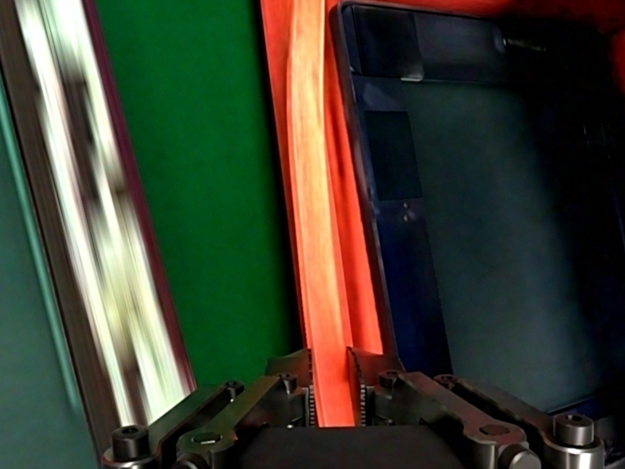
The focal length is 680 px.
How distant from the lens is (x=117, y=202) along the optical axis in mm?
245

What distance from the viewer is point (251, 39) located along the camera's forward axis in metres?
0.29

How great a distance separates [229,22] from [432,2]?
3.43 inches

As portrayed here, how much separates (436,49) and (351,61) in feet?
0.15

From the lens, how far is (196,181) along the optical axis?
0.27 metres

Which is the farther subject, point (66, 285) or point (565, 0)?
point (565, 0)

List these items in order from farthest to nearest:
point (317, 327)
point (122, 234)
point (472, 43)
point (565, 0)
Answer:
point (565, 0)
point (472, 43)
point (122, 234)
point (317, 327)

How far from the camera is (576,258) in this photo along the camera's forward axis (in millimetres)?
314

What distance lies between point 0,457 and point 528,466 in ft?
0.57

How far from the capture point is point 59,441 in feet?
0.75

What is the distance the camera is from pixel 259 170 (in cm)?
28.0

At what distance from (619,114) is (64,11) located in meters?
0.27

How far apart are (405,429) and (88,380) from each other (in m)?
0.13

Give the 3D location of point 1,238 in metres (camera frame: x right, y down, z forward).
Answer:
(-0.105, 0.001, 0.229)

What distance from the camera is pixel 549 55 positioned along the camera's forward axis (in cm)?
32.3

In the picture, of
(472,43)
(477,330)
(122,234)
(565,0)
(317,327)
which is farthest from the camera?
(565,0)

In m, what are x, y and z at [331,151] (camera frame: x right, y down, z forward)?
(0.007, -0.031, 0.254)

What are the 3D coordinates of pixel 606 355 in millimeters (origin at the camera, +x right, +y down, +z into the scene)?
(135, 55, 314)

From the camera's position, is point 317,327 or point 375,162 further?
point 375,162

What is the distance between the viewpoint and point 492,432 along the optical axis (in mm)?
123

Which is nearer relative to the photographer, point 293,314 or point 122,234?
point 122,234

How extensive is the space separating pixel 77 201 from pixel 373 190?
107mm

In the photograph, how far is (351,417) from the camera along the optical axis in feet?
0.73
